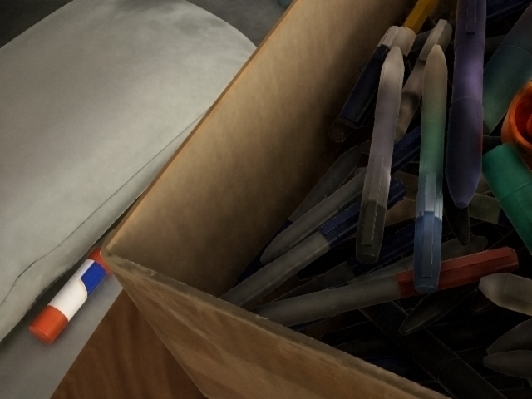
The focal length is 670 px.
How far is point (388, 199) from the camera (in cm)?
21.5
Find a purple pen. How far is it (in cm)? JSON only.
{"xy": [463, 155], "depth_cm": 20.6}
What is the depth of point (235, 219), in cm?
22.1
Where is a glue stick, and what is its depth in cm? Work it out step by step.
Pixel: (96, 267)
Opposite edges: (62, 287), (82, 304)
Apparent span = sqrt((82 - 62)^2 + (304 - 287)^2) = 26 px
Physical span ≈ 2.6 cm
Depth = focal length * physical span / apparent span = 670 * 2.6 / 26 = 67.0 cm
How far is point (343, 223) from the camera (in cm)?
21.1
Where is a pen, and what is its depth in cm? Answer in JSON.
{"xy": [377, 187], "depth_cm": 20.6}
